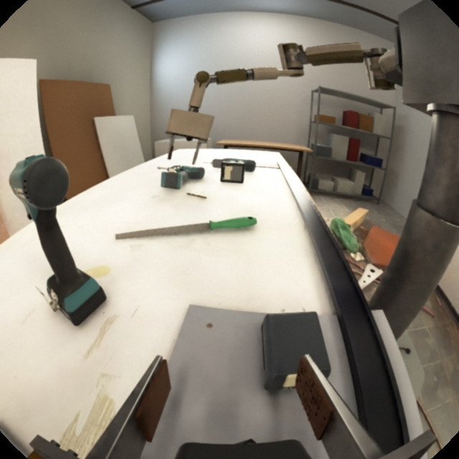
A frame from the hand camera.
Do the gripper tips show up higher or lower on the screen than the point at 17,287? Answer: lower
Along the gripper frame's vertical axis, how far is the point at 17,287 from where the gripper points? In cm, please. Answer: 2.0 cm down
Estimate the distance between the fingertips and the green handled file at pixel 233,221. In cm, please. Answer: ~34.9 cm
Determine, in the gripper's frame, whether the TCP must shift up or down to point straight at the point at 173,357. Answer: down
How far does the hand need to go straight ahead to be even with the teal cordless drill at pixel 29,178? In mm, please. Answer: ~14 mm
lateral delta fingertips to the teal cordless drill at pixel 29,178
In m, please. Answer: 0.172 m to the left
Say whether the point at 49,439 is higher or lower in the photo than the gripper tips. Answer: lower
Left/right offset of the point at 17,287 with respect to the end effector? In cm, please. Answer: 39.1 cm to the left
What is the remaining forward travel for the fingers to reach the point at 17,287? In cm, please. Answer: ~13.0 cm
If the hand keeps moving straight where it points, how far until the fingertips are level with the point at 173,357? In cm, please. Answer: ~8.1 cm
